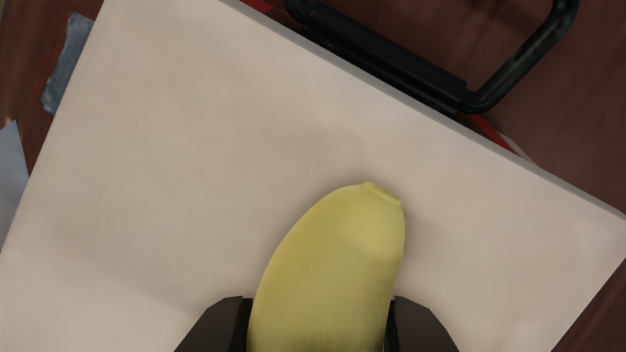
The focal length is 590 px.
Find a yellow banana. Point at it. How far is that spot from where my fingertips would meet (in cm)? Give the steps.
Where the fingertips would meet: pixel (317, 327), depth ≈ 15.5 cm
Yellow banana: pixel (323, 274), depth ≈ 12.4 cm
Ahead = object depth - fingertip depth = 12.4 - 15.5 = -3.1 cm
Right of the fingertips ≈ 0.1 cm
Down from the fingertips ≈ -1.9 cm
Straight-line distance = sqrt(ahead^2 + right^2 + down^2) = sqrt((-3.1)^2 + 0.1^2 + (-1.9)^2) = 3.6 cm
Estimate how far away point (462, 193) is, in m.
0.153
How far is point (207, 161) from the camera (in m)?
0.151
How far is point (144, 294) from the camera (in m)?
0.166
